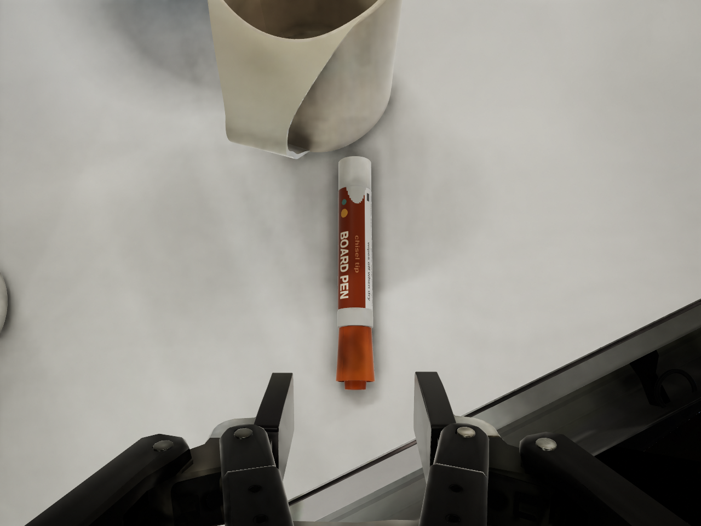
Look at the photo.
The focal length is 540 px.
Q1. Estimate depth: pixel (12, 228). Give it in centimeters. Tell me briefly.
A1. Pixel (12, 228) is at a depth of 28.5 cm.

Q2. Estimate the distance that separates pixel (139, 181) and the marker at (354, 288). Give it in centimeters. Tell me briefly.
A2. Pixel (139, 181) and the marker at (354, 288) sit about 13.2 cm from each other.

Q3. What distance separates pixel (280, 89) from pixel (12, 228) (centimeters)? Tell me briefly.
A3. The distance separating pixel (280, 89) and pixel (12, 228) is roughly 17.7 cm.

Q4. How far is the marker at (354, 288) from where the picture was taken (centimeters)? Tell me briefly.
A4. From where the picture was taken, the marker at (354, 288) is about 26.3 cm away.

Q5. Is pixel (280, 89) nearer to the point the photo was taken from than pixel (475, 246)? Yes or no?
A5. yes

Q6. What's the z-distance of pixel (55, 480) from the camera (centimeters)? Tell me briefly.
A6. Pixel (55, 480) has a depth from the camera of 25.8 cm.

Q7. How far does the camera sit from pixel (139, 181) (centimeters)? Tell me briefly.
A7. From the viewpoint of this photo, pixel (139, 181) is 29.1 cm away.

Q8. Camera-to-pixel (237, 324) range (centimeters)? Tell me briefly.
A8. Pixel (237, 324) lies at roughly 27.4 cm from the camera.

